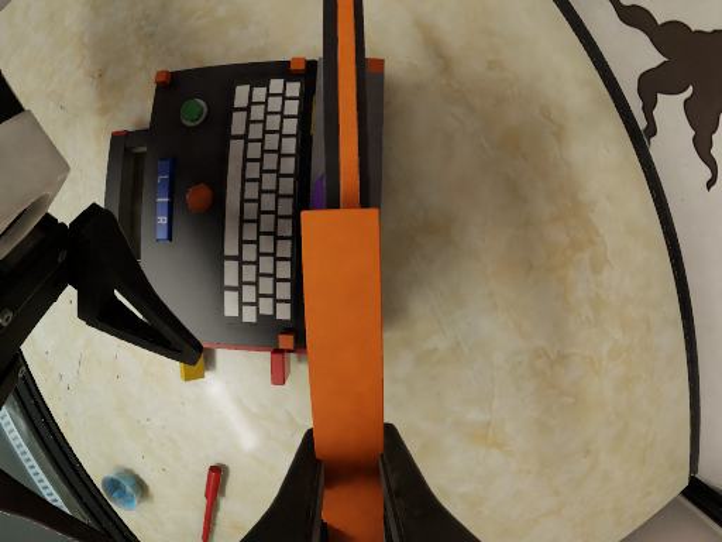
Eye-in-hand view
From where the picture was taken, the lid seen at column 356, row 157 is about 9.0 centimetres away.
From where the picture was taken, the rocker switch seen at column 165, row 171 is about 23.2 centimetres away.
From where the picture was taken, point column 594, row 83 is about 27.9 centimetres away.
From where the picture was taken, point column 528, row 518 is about 31.2 centimetres away.
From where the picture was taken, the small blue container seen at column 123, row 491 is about 29.8 centimetres away.
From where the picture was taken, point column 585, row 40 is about 29.7 centimetres away.
